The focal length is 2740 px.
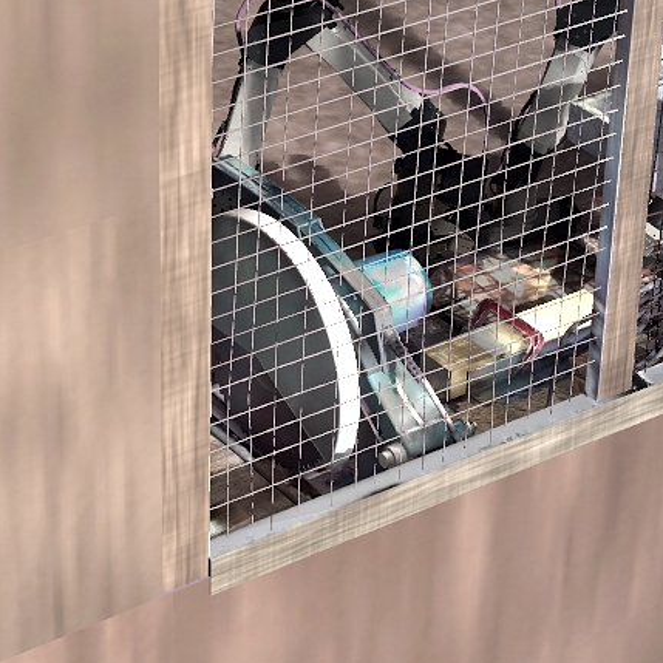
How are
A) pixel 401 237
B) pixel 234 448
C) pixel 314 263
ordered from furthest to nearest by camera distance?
pixel 401 237 > pixel 234 448 > pixel 314 263

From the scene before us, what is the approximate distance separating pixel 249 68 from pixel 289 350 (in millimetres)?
503

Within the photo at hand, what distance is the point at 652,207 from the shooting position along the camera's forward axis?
12.762 feet

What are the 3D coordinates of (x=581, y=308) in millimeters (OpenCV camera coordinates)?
(353, -33, 3869)

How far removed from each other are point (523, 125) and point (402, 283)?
507 mm

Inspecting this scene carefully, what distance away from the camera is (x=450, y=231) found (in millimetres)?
3904

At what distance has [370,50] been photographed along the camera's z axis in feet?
12.335

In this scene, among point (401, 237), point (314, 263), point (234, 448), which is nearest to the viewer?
point (314, 263)

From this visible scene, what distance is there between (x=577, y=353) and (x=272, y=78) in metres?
0.574

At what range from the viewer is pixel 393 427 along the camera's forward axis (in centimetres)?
346.4

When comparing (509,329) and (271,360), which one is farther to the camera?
(509,329)

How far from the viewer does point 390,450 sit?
11.325 ft

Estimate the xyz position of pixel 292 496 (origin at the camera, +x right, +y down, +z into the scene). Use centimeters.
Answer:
(-5.0, 21.3, 354.1)

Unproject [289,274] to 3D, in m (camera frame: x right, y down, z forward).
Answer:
(-0.052, -0.071, 3.414)

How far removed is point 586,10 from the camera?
3.810m

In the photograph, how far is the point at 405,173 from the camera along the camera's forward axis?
3831 millimetres

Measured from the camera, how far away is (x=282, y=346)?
3481 mm

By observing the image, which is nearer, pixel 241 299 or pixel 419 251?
pixel 241 299

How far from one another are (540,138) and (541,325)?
1.010ft

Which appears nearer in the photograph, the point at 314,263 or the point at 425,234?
the point at 314,263

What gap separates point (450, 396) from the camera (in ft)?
12.269

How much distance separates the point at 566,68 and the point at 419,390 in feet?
2.104

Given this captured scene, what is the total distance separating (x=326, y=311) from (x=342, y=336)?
0.036 m
